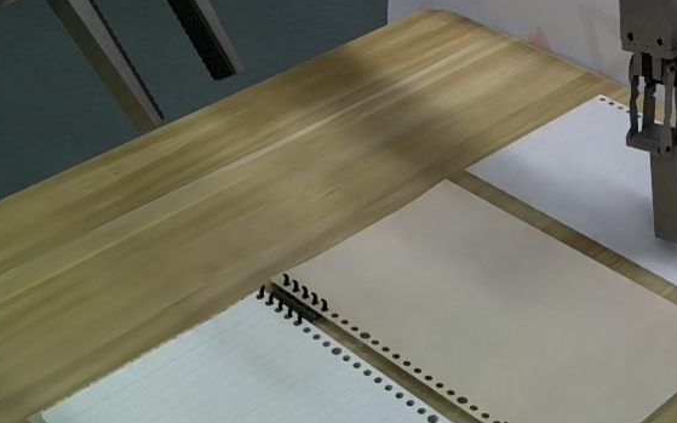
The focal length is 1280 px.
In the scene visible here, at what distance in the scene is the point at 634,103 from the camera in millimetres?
865

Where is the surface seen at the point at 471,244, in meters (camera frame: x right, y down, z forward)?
(0.097, 0.024, 0.928)

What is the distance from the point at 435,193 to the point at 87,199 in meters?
0.26

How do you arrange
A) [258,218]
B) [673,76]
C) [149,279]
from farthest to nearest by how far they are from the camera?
1. [258,218]
2. [149,279]
3. [673,76]

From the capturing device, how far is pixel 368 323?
85.1 centimetres

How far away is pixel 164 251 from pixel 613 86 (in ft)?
1.45

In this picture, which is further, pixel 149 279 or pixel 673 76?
pixel 149 279

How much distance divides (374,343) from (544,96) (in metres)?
0.36

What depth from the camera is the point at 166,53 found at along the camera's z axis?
8.951ft

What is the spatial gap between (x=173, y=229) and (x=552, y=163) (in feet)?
1.00

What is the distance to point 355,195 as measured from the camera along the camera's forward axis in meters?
0.98

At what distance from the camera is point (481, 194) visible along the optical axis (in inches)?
38.78

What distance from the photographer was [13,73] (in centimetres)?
265.1

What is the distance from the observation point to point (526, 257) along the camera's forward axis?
35.99 inches

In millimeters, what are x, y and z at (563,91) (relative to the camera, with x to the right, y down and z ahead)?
(197, -105, 1118)

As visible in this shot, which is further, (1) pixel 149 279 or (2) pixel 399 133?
(2) pixel 399 133

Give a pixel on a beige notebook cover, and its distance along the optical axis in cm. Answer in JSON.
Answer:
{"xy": [543, 329], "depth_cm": 85.1}

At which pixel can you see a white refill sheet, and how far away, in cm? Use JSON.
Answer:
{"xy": [558, 163], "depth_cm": 101.9}

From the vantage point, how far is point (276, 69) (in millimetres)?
2679
